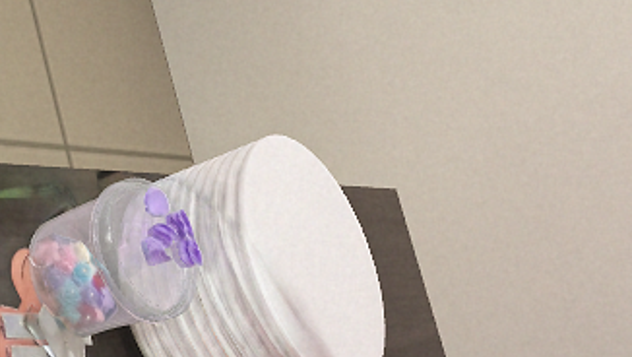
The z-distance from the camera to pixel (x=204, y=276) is 3 ft.
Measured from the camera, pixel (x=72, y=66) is 7 ft away.
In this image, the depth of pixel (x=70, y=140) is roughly 7 ft.
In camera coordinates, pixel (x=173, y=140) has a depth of 8 ft.
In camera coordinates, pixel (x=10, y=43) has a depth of 7 ft.
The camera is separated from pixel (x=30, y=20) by 7 ft.
